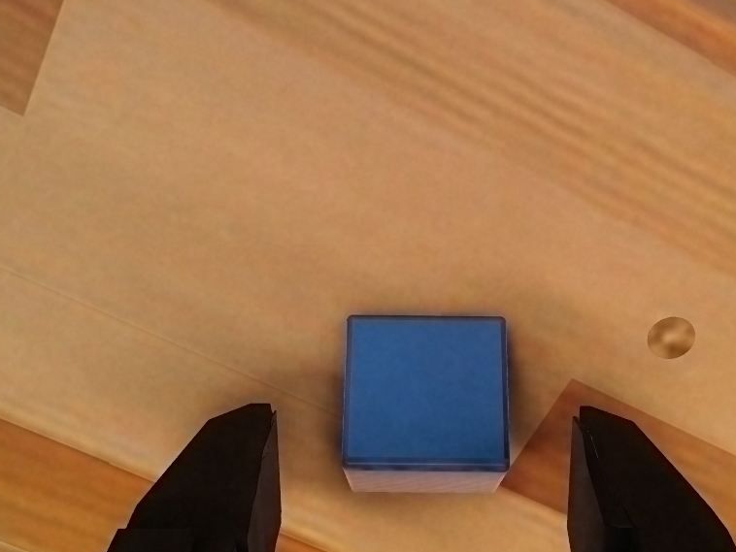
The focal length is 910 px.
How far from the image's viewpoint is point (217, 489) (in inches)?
5.31

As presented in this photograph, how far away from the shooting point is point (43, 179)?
0.160 metres

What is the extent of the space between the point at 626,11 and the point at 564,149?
24mm

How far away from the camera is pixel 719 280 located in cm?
16.2

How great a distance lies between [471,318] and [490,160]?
3.0cm

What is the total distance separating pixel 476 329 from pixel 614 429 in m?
0.031

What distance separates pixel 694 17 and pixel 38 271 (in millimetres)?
121

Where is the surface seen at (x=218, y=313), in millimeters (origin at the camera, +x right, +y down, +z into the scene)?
(-27, 7, 169)

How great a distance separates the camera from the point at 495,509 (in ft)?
0.606

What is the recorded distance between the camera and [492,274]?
163 mm

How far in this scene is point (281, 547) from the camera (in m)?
0.191

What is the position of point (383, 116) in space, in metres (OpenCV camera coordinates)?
(0.003, -0.027, 0.153)

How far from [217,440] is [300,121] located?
54 millimetres

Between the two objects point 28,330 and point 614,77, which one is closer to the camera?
point 614,77

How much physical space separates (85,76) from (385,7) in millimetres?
50

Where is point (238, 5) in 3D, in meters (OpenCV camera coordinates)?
(-0.020, -0.043, 0.147)

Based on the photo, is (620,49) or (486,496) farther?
(486,496)

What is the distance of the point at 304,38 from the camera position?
0.148 meters

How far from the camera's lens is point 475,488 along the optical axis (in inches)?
6.92

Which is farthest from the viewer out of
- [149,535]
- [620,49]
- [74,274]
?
[74,274]

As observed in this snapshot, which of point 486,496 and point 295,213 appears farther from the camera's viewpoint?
point 486,496

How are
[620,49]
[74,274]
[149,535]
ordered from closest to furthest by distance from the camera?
[149,535] < [620,49] < [74,274]

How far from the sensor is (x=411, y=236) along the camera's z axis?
6.35 inches
